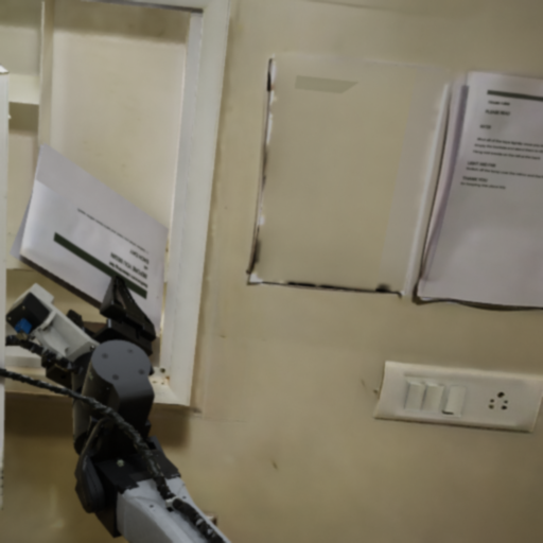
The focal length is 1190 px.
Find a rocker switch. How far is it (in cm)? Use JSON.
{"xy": [416, 389], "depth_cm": 155.4}
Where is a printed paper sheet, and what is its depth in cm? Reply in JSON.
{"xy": [89, 244], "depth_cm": 130.4}
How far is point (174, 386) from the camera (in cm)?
142.2
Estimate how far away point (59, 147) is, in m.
1.398
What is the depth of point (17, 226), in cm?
144.3
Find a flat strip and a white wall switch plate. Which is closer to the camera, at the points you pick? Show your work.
Flat strip: at (311, 83), depth ≈ 136.8 cm
White wall switch plate: at (498, 392), depth ≈ 156.5 cm
Depths: 136.8 < 156.5
Closer to the camera: flat strip
